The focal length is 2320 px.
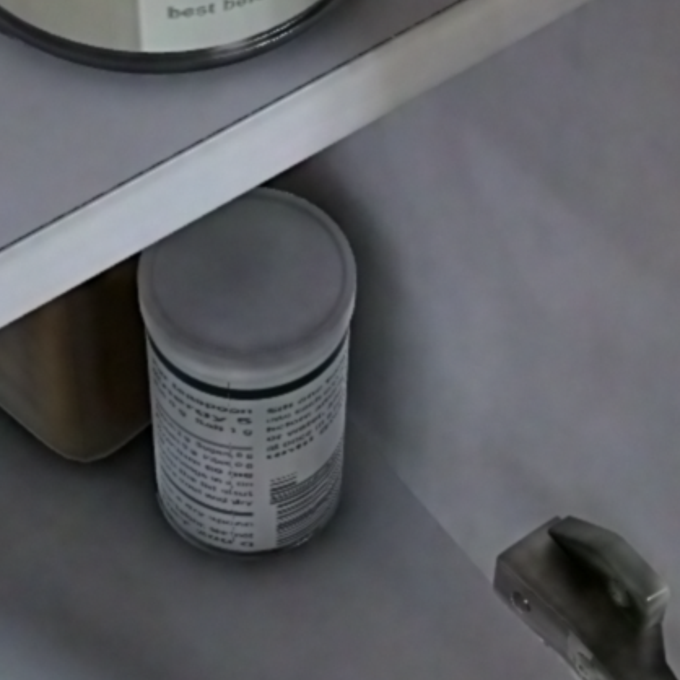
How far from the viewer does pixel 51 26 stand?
0.370 metres

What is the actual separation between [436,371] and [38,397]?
120 mm

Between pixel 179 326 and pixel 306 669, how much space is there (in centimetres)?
11.8

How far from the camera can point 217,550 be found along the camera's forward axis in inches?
26.53

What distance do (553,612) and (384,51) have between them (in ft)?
0.794

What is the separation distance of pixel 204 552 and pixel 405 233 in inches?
5.09

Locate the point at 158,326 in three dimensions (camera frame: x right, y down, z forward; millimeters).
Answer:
(-47, -4, 596)

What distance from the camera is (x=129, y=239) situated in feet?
1.219

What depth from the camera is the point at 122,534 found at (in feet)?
2.230

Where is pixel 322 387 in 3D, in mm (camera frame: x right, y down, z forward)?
(-5, 13, 618)

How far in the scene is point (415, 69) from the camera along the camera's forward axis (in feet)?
1.277

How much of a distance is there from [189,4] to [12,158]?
1.44 inches

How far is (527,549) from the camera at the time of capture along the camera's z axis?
59.5cm

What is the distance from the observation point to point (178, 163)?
1.198 feet

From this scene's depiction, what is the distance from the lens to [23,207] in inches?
14.08

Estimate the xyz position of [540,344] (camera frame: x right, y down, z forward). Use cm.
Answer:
(4.9, 0.1, 56.9)

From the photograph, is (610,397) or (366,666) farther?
(366,666)

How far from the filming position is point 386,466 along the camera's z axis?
69.5 centimetres

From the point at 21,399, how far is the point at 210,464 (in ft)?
0.243
